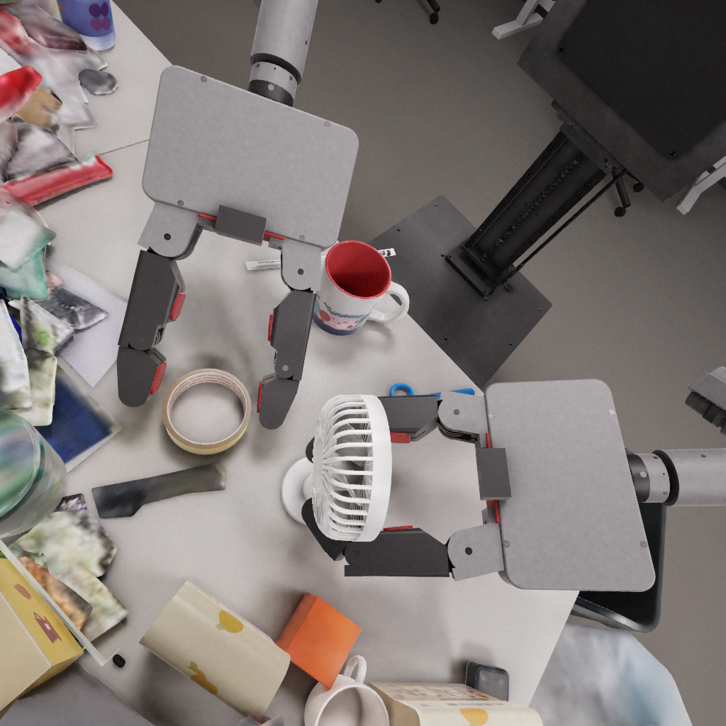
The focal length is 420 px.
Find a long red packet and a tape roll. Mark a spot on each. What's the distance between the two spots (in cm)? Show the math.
Long red packet: at (39, 191), depth ≈ 47.8 cm
Tape roll: at (183, 383), depth ≈ 44.0 cm
Difference in the image plane ≈ 28.3 cm
Depth difference = 47.8 − 44.0 = 3.8 cm
Total distance = √(difference in the image plane² + depth difference²) = √(28.3² + 3.8²) = 28.6 cm
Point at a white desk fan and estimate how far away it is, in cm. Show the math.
Position in the image: (363, 473)
Opposite edges: (331, 539), (343, 395)
Apparent span = √((343 − 331)² + (539 − 395)²) = 144 px
True span ≈ 10.1 cm
Depth = focal length × true span / apparent span = 420 × 10.1 / 144 = 29.5 cm
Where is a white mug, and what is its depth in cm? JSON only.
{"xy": [350, 288], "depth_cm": 57.7}
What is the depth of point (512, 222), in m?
1.140
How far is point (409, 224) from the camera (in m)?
1.283
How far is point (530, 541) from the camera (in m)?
0.346
